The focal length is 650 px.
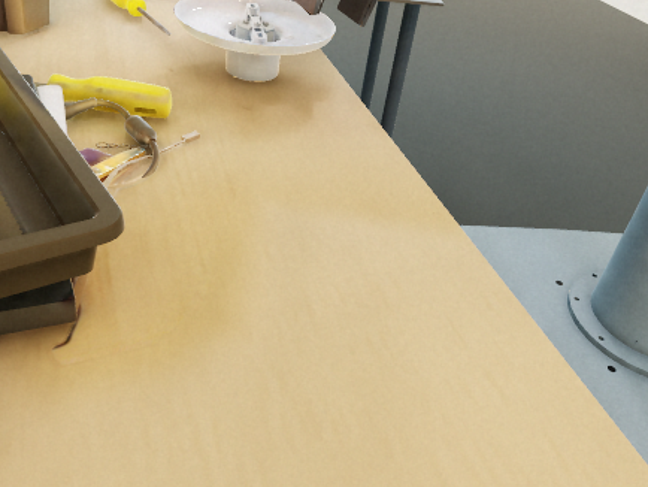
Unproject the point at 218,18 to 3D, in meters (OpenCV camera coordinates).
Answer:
(-0.096, -0.207, 0.585)

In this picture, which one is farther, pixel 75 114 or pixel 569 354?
pixel 569 354

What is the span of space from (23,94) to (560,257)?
978mm

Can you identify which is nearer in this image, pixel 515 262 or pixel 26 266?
pixel 26 266

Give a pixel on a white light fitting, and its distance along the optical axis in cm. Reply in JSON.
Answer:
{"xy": [238, 21], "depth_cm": 57.0}

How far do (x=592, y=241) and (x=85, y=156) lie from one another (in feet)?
3.312

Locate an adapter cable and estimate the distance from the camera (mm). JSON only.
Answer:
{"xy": [145, 132], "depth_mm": 450}

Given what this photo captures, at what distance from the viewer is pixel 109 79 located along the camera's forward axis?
1.583 ft

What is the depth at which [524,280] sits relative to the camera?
1.062 m

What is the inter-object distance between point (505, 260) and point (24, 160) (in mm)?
888

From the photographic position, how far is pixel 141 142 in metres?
0.452

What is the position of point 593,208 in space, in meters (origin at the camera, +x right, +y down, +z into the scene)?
(0.845, -0.111, 1.995)

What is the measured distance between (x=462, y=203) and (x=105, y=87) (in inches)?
60.59

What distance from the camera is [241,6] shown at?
61.9 cm

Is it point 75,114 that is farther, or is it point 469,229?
point 469,229

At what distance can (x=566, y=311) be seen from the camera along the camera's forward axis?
3.316 feet

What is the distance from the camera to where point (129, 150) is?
445mm

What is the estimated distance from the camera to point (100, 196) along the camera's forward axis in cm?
28.3

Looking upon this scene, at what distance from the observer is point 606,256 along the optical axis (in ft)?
3.782
